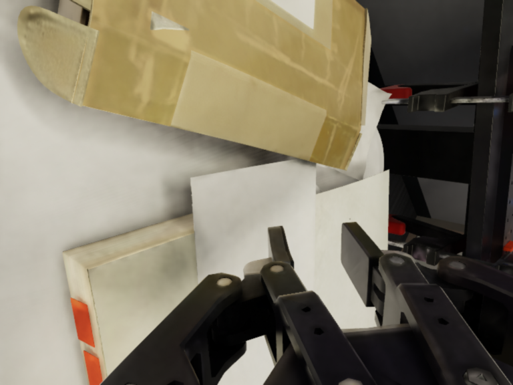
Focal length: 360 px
Seen from the wrist camera, the surface at (43,154) is offset from the fingertips by 0.153 m to the left.
Relative to where the gripper currently aims, the surface at (336,32) lies 0.054 m to the right and 0.113 m up.
The remaining forward travel before the fingers are even with the surface at (43,154) is 0.072 m.
The gap between the jaw tips and the surface at (292,208) is about 0.160 m.
To be level with the surface at (336,32), the gripper must still advance 0.180 m.
